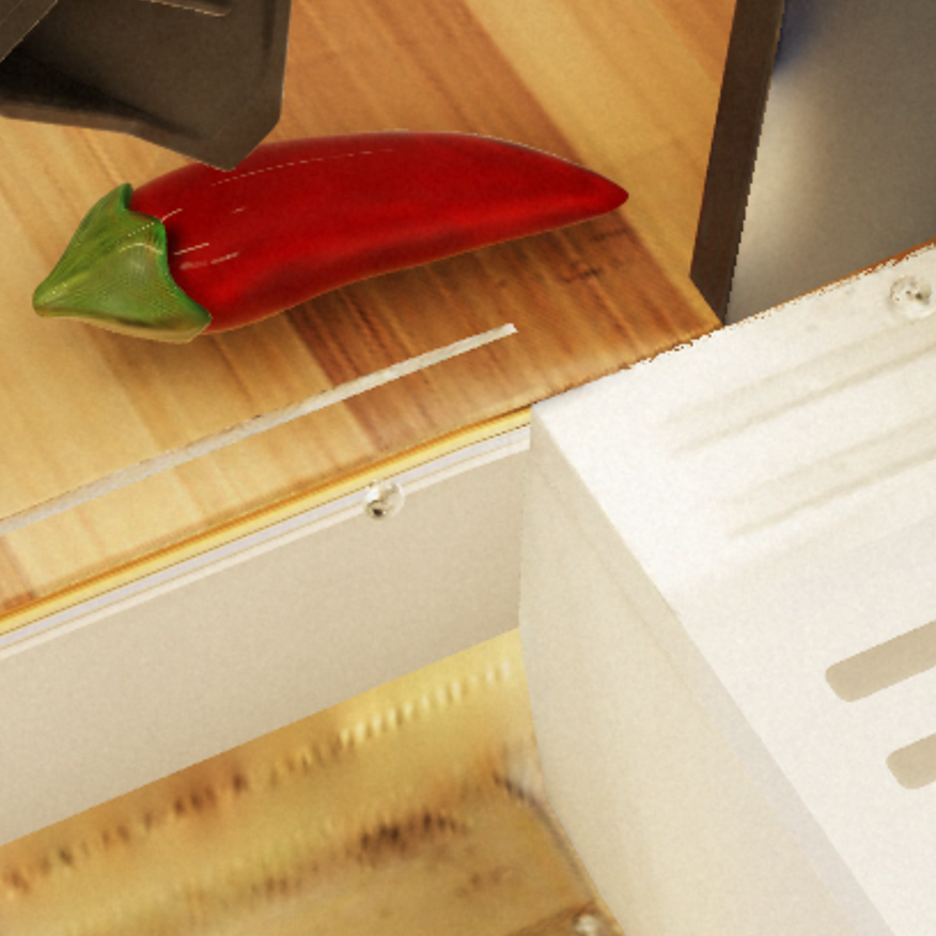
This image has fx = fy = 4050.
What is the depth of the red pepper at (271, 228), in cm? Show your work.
True size ≈ 8.6 cm
Endpoints: (32, 300), (535, 149)
Size in pixels = sqrt((535 - 32)^2 + (300 - 149)^2) = 525 px
Distance from the camera = focal length * true size / size in pixels = 4050 * 8.6 / 525 = 66.3 cm
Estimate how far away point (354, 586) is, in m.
0.67
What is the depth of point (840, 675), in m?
0.62
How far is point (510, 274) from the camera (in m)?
0.67
